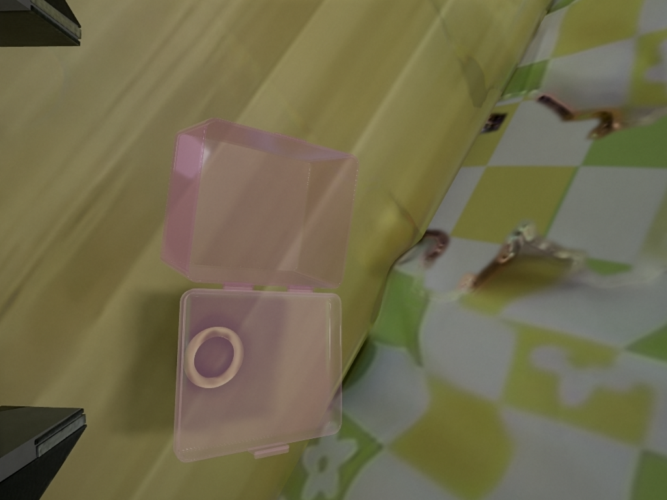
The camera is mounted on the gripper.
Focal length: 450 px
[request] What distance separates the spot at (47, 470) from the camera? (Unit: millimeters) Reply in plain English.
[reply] Looking through the camera, the spot at (47, 470) is about 117 mm away.
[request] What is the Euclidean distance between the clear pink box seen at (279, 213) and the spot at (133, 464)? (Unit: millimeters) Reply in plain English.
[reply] The real-world distance between the clear pink box seen at (279, 213) and the spot at (133, 464) is approximately 178 mm.
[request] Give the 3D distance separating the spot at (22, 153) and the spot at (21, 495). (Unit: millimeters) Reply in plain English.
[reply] A string stretched from the spot at (22, 153) to the spot at (21, 495) would measure 173 mm.
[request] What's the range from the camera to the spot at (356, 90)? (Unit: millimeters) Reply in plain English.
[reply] The distance from the camera to the spot at (356, 90) is 331 mm.
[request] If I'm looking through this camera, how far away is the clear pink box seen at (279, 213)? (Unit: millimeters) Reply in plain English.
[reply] The clear pink box seen at (279, 213) is at a depth of 304 mm.
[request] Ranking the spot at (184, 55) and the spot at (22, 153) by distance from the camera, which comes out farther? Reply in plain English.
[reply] Between the spot at (22, 153) and the spot at (184, 55), the one that lies farther from the camera is the spot at (184, 55).
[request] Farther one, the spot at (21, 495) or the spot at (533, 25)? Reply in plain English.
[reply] Between the spot at (21, 495) and the spot at (533, 25), the object deeper in the scene is the spot at (533, 25).
